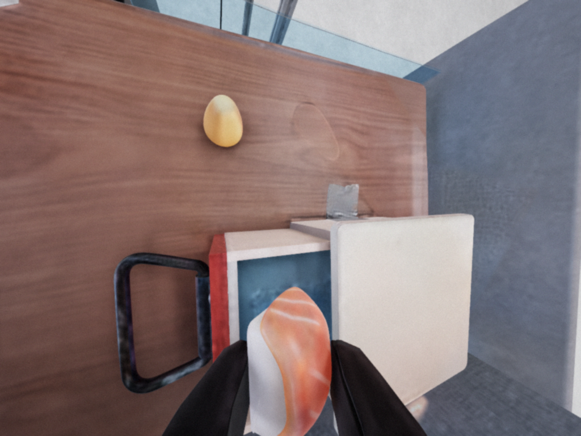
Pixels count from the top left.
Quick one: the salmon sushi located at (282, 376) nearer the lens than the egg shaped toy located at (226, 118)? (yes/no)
yes
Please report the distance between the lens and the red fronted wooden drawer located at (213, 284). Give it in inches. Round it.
~4 in
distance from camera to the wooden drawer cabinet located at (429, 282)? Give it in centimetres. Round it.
~14 cm
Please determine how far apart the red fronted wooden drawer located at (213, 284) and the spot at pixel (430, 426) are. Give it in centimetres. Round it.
~26 cm
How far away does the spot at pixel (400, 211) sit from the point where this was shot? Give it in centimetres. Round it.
~26 cm
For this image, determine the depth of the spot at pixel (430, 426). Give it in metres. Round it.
~0.18 m
